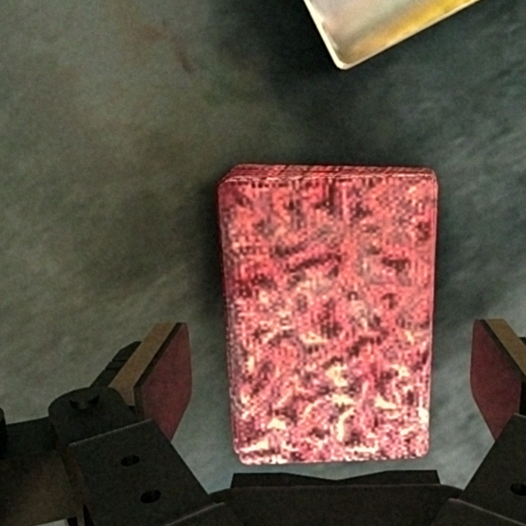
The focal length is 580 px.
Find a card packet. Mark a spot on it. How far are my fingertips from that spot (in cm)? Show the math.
Where the fingertips would meet: at (331, 351), depth ~ 15.3 cm
Card packet: at (328, 289), depth ~ 16.4 cm
Ahead = object depth - fingertip depth = 16.4 - 15.3 = 1.1 cm
Right of the fingertips ~ -0.1 cm
Down from the fingertips ~ -1.6 cm
Straight-line distance = sqrt(ahead**2 + right**2 + down**2) = sqrt(1.1**2 + (-0.1)**2 + (-1.6)**2) = 1.9 cm
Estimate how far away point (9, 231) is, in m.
0.168
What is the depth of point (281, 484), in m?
0.085
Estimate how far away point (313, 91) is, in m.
0.160
